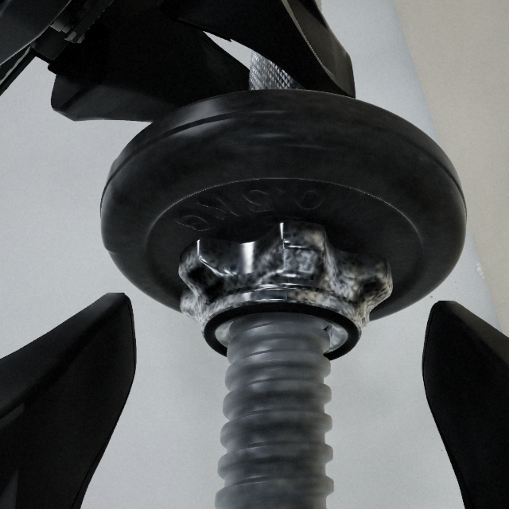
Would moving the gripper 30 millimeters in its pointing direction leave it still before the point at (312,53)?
yes

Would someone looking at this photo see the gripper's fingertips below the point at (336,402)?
No.

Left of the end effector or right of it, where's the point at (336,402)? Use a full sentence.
From the hand's current position, the point at (336,402) is to the right.

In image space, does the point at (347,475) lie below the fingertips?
Yes.

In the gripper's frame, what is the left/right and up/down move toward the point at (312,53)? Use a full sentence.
The lateral and vertical move bringing the gripper in line with the point at (312,53) is 9 millimeters right and 62 millimeters up.

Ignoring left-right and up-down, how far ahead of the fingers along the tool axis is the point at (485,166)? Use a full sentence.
Along the gripper's pointing direction, the point at (485,166) lies ahead of the fingertips by 381 millimeters.

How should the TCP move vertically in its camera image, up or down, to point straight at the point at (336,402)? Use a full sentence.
The gripper, to aim squarely at the point at (336,402), must move in the image down.

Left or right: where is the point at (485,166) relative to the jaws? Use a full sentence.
With the gripper as reference, the point at (485,166) sits to the right.

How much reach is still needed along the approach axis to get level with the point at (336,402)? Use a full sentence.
Along where the gripper points, the separation between its tips and the point at (336,402) is 330 millimeters.

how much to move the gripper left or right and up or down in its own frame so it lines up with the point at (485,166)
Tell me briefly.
You'd move 197 millimeters right and 55 millimeters down.

